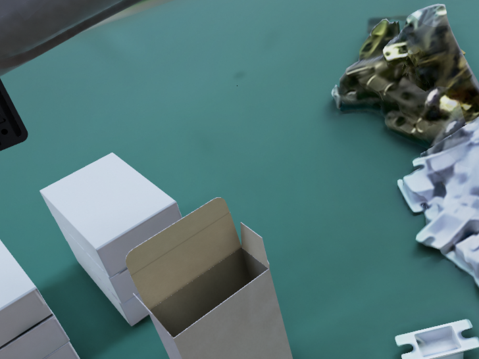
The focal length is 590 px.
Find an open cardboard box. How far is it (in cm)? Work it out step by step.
Position in the image: (175, 276)
Opposite edges: (143, 305), (270, 274)
Size in the image = sqrt((270 - 143)^2 + (305 - 274)^2) = 131 px
Real size ≈ 7.8 cm
Distance = focal length * real size / size in the image = 590 * 7.8 / 131 = 35.1 cm
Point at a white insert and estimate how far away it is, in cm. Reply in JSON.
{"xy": [447, 340], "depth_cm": 44.1}
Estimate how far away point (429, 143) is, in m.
0.625
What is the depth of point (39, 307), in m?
0.421
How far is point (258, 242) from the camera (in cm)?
36.8
